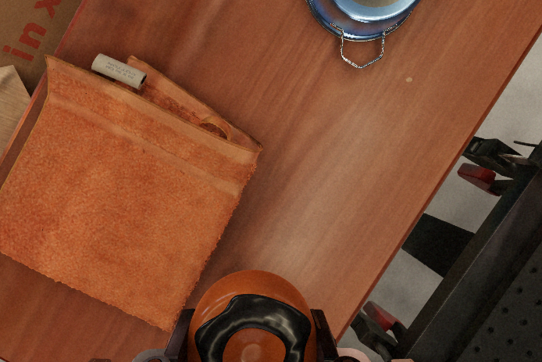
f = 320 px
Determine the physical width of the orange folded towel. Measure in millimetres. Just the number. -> 173
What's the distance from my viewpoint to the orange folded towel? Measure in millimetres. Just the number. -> 253
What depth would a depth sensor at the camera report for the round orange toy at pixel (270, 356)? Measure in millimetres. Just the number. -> 141
